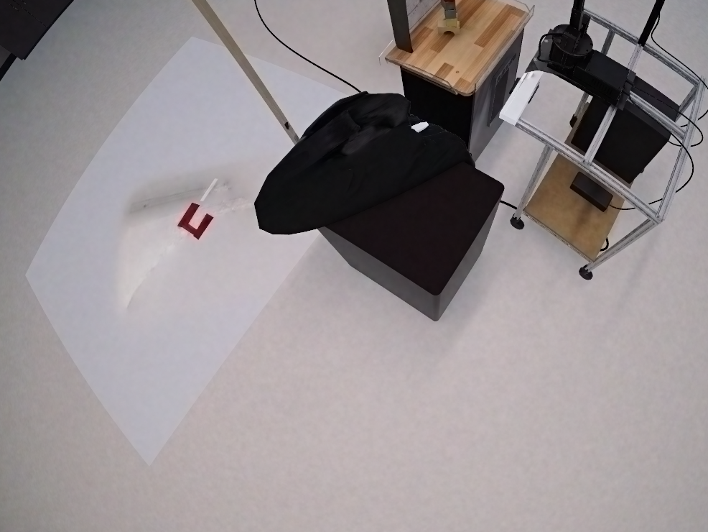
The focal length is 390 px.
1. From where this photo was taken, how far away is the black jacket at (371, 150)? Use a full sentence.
The range from the camera to the black jacket at (371, 150) is 86.0 cm.
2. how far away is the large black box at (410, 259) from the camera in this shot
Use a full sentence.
From the viewpoint of this photo, the large black box at (410, 259) is 82.9 cm away.
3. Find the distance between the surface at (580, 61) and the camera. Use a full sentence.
Seen from the camera, the surface at (580, 61) lies at a depth of 71.9 cm.
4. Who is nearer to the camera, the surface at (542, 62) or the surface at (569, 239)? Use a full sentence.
Between the surface at (542, 62) and the surface at (569, 239), the one more in the foreground is the surface at (542, 62).
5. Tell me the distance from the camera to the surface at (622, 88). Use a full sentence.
The camera is separated from the surface at (622, 88) by 68.8 cm.
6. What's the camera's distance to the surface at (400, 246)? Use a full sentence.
Looking through the camera, the surface at (400, 246) is about 83.9 cm away.
